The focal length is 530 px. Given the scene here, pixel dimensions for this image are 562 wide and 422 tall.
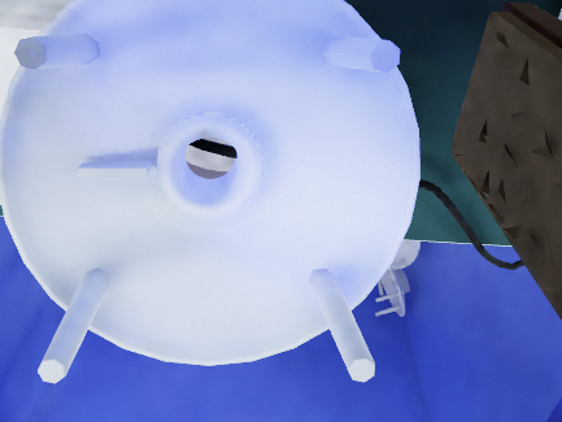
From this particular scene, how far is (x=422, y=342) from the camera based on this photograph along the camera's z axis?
2.184 feet

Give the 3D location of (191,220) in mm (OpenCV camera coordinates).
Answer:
(-21, 2, 117)

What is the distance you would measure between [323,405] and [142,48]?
0.610 m

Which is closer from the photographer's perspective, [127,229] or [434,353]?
[127,229]

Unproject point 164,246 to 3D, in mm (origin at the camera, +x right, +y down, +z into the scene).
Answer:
(-27, 7, 117)

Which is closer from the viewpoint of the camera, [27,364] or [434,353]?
[27,364]

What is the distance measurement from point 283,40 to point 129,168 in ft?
0.133

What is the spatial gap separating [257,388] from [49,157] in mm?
596

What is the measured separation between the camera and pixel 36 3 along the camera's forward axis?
0.111m

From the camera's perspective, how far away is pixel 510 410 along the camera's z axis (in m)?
0.447

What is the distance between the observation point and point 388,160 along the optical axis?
4.38 inches

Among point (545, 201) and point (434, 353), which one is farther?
point (434, 353)

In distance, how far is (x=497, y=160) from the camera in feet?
0.227

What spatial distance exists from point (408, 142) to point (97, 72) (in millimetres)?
64

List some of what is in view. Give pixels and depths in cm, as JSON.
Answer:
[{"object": "white cover", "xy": [85, 212], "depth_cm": 11.0}]

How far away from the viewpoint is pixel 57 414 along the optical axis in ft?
2.003

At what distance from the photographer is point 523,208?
65mm

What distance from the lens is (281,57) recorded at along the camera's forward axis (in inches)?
4.15
